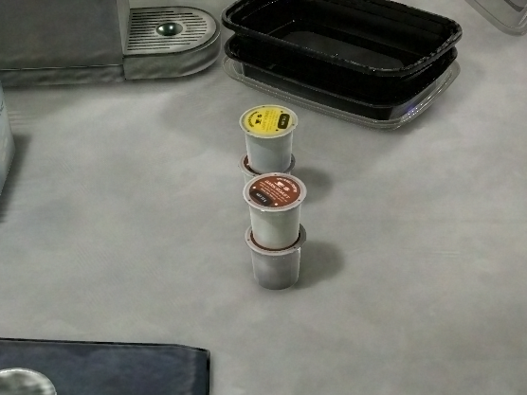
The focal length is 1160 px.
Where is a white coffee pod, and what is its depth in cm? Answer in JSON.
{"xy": [272, 201], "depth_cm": 90.6}
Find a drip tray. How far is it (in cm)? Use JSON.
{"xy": [172, 49], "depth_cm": 120.9}
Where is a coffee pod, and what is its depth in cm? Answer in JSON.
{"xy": [260, 140], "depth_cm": 98.3}
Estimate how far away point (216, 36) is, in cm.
122.5
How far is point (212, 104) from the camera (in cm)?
118.5
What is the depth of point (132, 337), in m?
0.931
